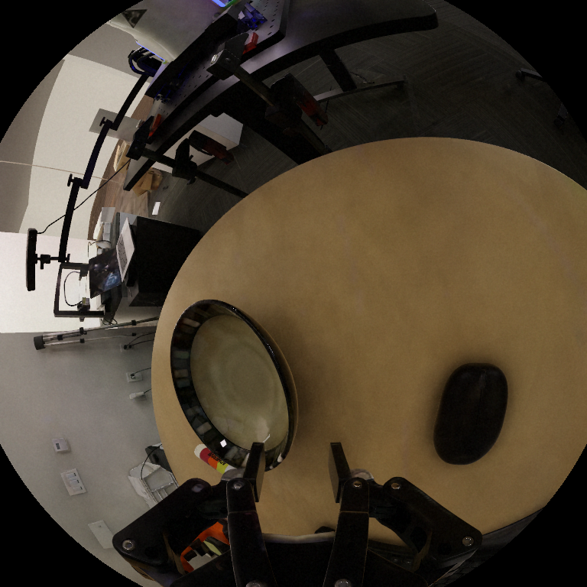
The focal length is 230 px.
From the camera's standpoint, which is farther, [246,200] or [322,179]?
[246,200]

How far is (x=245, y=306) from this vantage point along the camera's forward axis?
0.888 feet

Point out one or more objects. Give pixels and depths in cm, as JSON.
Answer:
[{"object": "open laptop", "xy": [107, 269], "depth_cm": 106.6}, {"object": "bowl", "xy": [217, 345], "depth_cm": 27.5}]

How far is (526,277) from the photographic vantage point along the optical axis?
11.5cm

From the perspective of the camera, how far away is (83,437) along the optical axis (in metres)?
0.756

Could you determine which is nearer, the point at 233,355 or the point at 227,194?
the point at 233,355

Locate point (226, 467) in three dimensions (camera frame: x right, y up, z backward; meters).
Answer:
(-0.103, -0.269, -0.269)

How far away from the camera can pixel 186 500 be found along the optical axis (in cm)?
6.2

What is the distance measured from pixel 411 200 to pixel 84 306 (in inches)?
67.88

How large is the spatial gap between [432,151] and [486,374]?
0.644ft

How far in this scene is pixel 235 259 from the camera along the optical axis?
0.283m

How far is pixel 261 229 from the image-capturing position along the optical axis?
0.260 meters

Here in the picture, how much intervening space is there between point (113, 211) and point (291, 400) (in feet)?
6.419

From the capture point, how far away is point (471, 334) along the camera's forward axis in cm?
14.3

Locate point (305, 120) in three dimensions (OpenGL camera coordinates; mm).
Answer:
(70, 1019, -1067)

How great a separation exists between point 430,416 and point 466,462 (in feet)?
0.188

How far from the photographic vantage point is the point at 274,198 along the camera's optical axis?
25.0 centimetres
